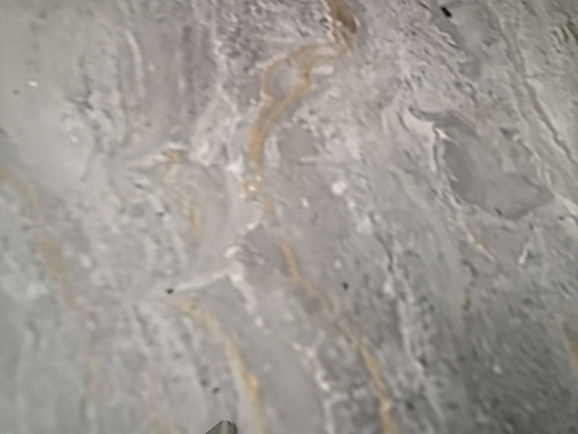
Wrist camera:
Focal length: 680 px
### From where the camera stands, is the surface at (252, 64) or the surface at (558, 388) closer?
The surface at (558, 388)

### What's the distance to the surface at (192, 154) from the camera position? Measure in m.
~0.154 m

### Find the depth of the surface at (327, 81). Measure in m.
~0.166 m

### How far does the surface at (201, 72) lie from the point of view of this shot? Measure in m.
~0.164 m

### Camera-to-surface at (112, 309) range? Measure in m.
~0.137 m

